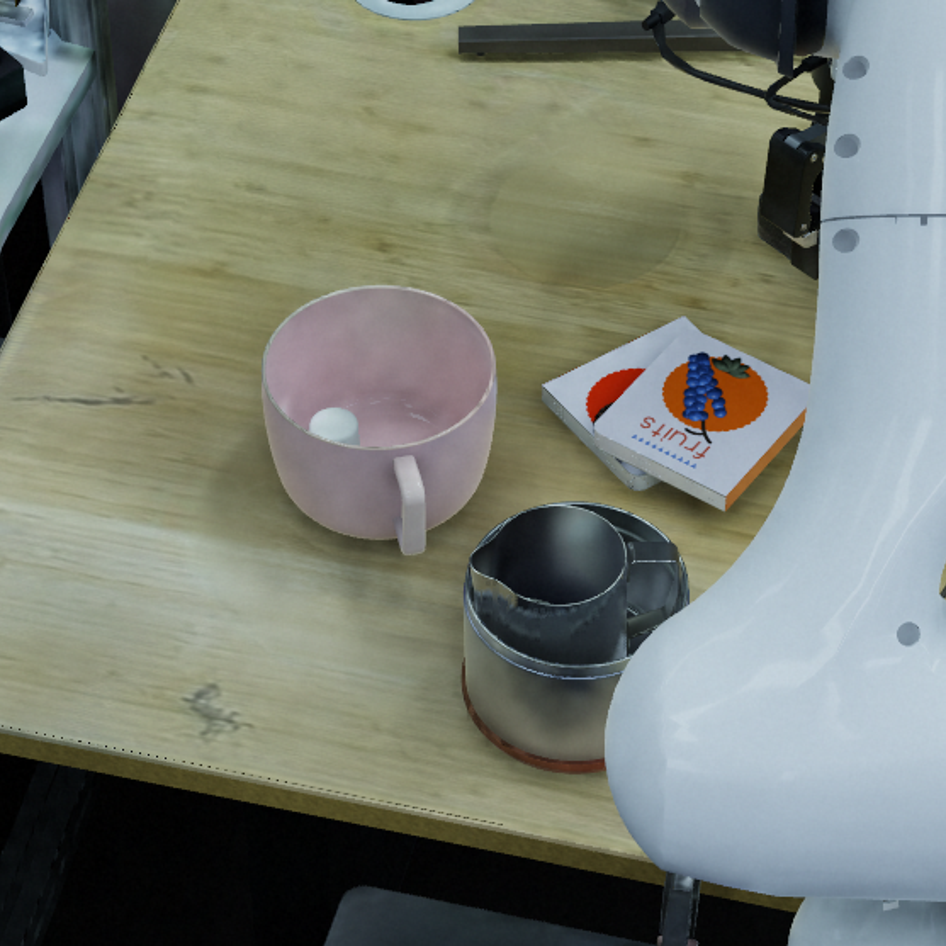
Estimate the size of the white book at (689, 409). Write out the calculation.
Physical size: about 9.1 cm
Edges: (633, 382), (777, 453)
Apparent size = sqrt((777 - 633)^2 + (453 - 382)^2) = 161 px
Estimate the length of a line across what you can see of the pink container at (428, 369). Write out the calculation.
Physical size: about 14.3 cm
Edges: (378, 285), (378, 539)
Apparent size = 539 - 285 = 254 px
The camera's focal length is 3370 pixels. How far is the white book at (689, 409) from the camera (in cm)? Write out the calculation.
Distance = focal length * physical size / apparent size = 3370 * 9.1 / 161 = 190.5 cm
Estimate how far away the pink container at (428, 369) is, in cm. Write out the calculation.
Distance = focal length * physical size / apparent size = 3370 * 14.3 / 254 = 189.7 cm
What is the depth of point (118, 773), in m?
1.753
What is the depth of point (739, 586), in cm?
121.7
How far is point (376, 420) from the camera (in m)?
1.890
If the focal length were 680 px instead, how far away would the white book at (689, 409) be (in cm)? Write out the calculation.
Distance = focal length * physical size / apparent size = 680 * 9.1 / 161 = 38.4 cm
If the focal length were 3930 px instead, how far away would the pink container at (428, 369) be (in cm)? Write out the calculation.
Distance = focal length * physical size / apparent size = 3930 * 14.3 / 254 = 221.3 cm
